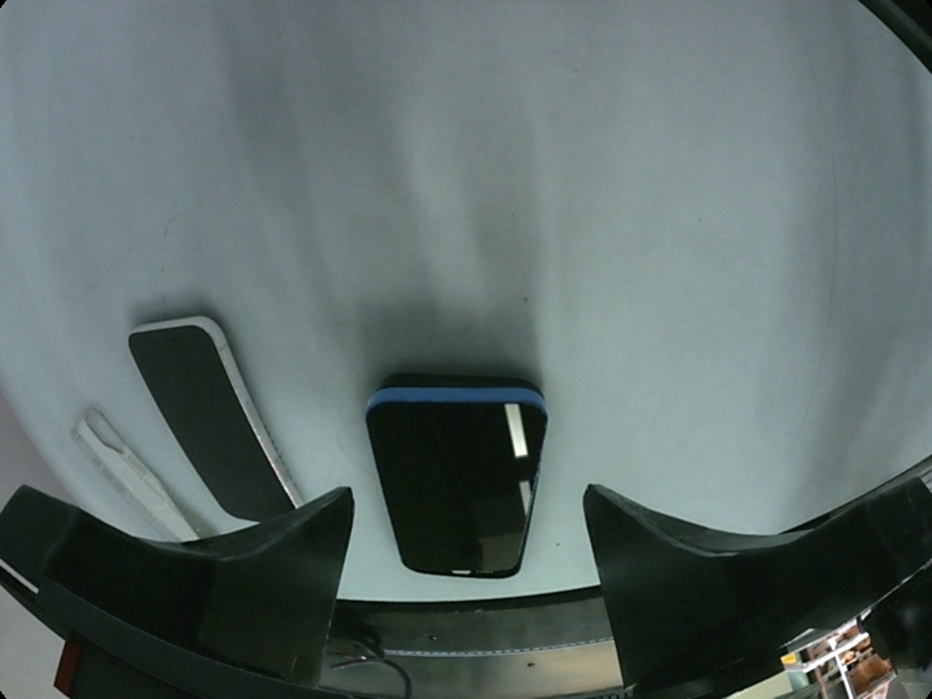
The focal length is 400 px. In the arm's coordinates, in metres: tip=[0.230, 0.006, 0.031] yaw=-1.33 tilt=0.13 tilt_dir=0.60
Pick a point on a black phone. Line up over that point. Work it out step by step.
Black phone: at (422, 460)
Where the gripper would land: (470, 443)
Offset right in the image: about -0.020 m
Offset up in the image: about -0.011 m
Image right, in the arm's axes = (cos(yaw), sin(yaw)) = (cos(-1.33), sin(-1.33)) = (0.238, -0.971)
Image up, in the arm's axes = (-sin(yaw), cos(yaw)) = (0.971, 0.238)
Move = offset right * image right + offset up * image up = -0.020 * (0.238, -0.971) + (-0.011) * (0.971, 0.238) = (-0.015, 0.017) m
Target = tip + move = (0.230, 0.006) + (-0.015, 0.017) = (0.215, 0.023) m
Length of the move = sqrt((-0.015)^2 + 0.017^2) = 0.023 m
Lined up already (within 0.02 m)? 0.023 >= 0.02, so no
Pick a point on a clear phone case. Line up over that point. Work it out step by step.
Clear phone case: at (91, 445)
Where the gripper would land: (470, 443)
Offset right in the image: about -0.319 m
Offset up in the image: about -0.065 m
Image right, in the arm's axes = (cos(yaw), sin(yaw)) = (cos(-1.33), sin(-1.33)) = (0.238, -0.971)
Image up, in the arm's axes = (-sin(yaw), cos(yaw)) = (0.971, 0.238)
Move = offset right * image right + offset up * image up = -0.319 * (0.238, -0.971) + (-0.065) * (0.971, 0.238) = (-0.139, 0.294) m
Target = tip + move = (0.230, 0.006) + (-0.139, 0.294) = (0.091, 0.300) m
Length of the move = sqrt((-0.139)^2 + 0.294^2) = 0.325 m
Lined up already (within 0.02 m)? 0.325 >= 0.02, so no
